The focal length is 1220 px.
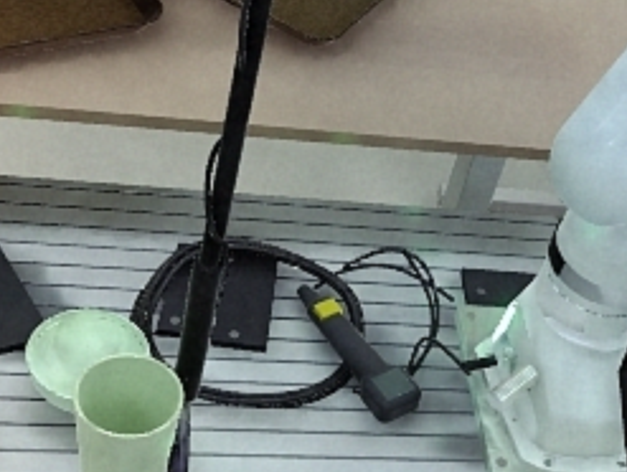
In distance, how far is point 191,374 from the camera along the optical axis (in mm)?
1074

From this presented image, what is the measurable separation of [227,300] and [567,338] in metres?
0.364

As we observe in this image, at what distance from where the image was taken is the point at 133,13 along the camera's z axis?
4.517ft

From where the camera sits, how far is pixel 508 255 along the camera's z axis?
1450 mm

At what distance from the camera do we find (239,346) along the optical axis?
4.177ft

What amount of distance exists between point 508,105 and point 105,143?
132.3cm

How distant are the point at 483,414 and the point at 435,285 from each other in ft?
0.583

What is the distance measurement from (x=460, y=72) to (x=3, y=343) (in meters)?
0.586

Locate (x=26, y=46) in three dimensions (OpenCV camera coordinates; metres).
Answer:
(-0.290, -0.192, 1.286)

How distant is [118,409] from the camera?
108.7 centimetres

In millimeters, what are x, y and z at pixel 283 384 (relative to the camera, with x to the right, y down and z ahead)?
(-31, 152, 1256)

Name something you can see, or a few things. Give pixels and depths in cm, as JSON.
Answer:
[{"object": "flat black bar", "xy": [6, 313], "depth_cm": 125.1}]

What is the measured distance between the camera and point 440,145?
4.356 ft

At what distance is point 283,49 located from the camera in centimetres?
138.4

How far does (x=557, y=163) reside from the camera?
101.5 centimetres
